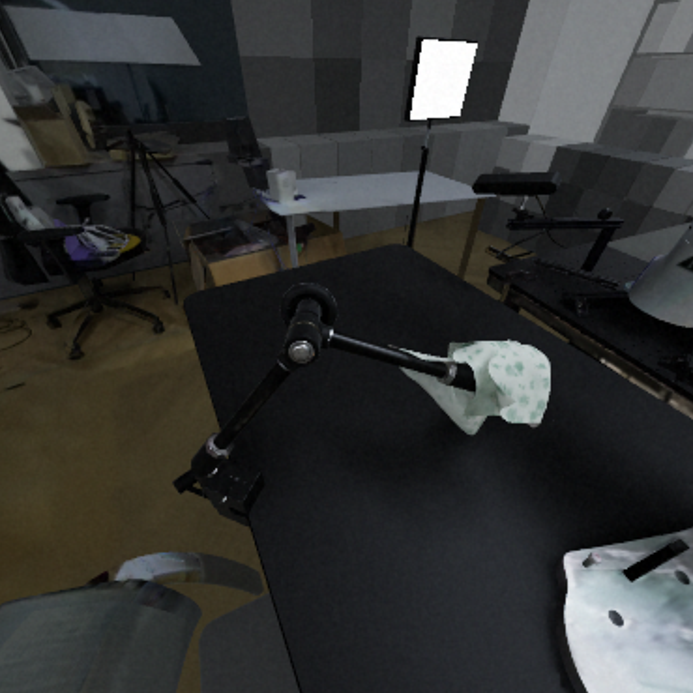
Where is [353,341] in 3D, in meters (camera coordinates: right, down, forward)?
(0.006, -0.006, 0.355)

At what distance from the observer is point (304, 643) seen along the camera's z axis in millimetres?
330

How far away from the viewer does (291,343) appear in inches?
12.18

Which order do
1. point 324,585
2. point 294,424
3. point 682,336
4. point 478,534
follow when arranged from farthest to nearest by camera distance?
1. point 682,336
2. point 294,424
3. point 478,534
4. point 324,585

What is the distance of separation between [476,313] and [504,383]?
45.2 centimetres

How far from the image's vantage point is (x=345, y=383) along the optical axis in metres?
0.59

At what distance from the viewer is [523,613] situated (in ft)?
1.15

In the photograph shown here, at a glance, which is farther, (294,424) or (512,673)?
(294,424)

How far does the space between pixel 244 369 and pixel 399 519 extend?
373mm

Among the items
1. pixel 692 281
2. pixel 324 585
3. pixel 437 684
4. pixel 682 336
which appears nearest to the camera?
pixel 437 684

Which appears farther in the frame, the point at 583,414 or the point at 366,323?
the point at 366,323

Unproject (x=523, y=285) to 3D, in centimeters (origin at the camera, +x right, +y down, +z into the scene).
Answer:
(45.3, -15.8, 81.7)

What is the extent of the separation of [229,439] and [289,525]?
13.9cm

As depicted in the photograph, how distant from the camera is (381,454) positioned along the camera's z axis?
19.07 inches

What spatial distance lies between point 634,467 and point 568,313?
0.37 m

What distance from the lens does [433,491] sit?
0.44m

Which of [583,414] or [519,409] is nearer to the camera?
[519,409]

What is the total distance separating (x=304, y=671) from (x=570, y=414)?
0.51 metres

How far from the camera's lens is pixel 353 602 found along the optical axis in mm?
355

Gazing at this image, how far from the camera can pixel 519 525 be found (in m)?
0.41

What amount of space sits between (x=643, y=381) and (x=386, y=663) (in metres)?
0.65

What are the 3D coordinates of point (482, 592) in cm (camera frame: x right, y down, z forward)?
(14.9, 27.2, 36.2)

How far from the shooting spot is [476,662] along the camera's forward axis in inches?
12.67
